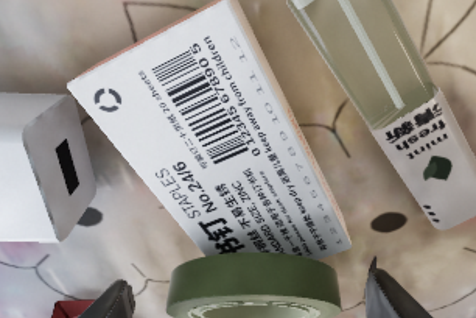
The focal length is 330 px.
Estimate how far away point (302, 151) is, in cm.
7.4
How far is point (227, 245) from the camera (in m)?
0.09
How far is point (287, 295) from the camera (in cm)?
7.5
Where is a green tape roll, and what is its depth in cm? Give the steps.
Position in the image: (220, 278)
Edge pixels: (168, 289), (339, 289)
Size in the image = 339 - 168 = 171 px
Real size ~ 4.3 cm
Depth = focal length * real size / size in the image = 330 * 4.3 / 171 = 8.3 cm
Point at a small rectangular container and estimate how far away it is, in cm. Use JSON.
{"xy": [430, 164], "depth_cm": 8.2}
